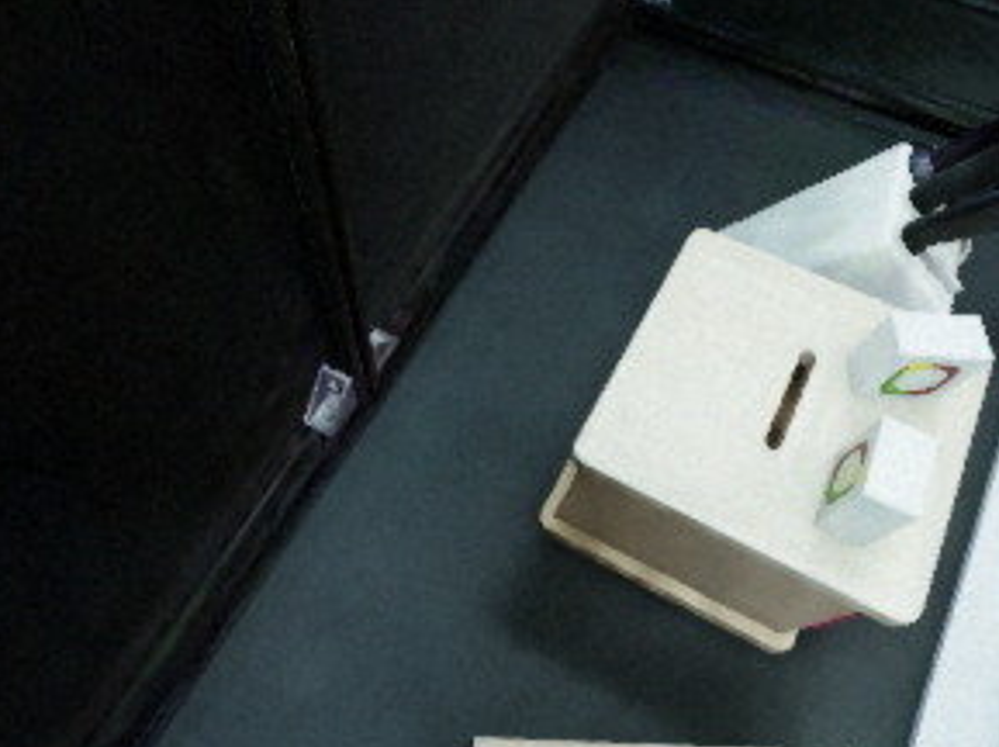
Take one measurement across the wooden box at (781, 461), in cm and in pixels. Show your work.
Physical size ≈ 18.0 cm
Edge pixels: (701, 615), (868, 298)
Size in pixels = √((868 − 701)² + (615 − 298)²) = 358 px
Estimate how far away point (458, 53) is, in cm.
35.8
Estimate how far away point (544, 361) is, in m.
0.440
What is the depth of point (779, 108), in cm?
54.1
